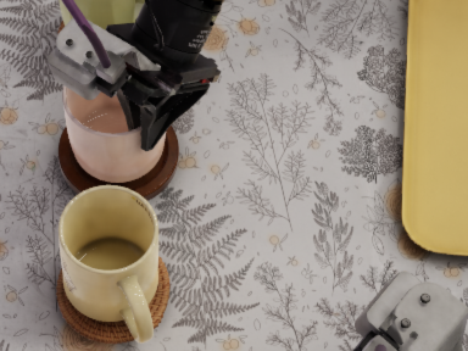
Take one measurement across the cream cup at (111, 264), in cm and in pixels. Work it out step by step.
Actual size ~ 8.0 cm
Edges: (60, 264), (158, 264)
Size in the image = 158 - 60 = 98 px
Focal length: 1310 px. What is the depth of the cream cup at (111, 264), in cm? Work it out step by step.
Depth = focal length * actual size / size in the image = 1310 * 8.0 / 98 = 106.9 cm
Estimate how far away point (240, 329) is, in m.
1.123
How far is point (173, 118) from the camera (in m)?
1.105
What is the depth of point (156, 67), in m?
1.001
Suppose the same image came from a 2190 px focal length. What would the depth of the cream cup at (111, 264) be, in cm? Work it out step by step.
Depth = focal length * actual size / size in the image = 2190 * 8.0 / 98 = 178.8 cm
